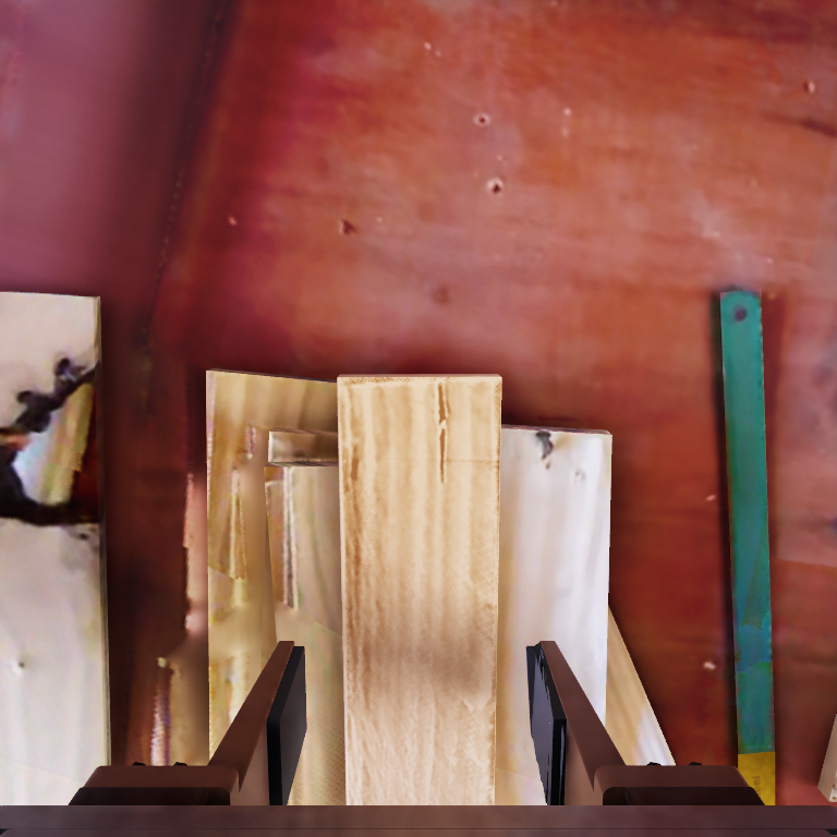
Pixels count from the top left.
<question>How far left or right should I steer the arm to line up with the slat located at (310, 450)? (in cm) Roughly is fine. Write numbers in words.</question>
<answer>Left: three centimetres.</answer>
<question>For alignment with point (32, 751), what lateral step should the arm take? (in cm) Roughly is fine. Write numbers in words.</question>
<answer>Left: thirteen centimetres.</answer>
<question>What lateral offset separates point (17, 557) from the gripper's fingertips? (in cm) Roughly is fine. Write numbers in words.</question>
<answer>Left: twelve centimetres.</answer>
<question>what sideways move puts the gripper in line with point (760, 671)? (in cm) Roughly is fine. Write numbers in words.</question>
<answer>Right: eleven centimetres.</answer>
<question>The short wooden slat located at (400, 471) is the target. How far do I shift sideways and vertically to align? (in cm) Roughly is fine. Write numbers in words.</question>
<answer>Left: zero centimetres and up: six centimetres.</answer>
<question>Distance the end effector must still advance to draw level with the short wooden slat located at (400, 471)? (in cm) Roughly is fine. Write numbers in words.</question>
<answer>One centimetre.</answer>
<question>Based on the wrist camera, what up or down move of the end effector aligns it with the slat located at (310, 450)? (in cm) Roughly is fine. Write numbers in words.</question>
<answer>Up: six centimetres.</answer>
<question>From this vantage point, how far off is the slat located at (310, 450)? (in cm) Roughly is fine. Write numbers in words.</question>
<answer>Twenty-one centimetres.</answer>
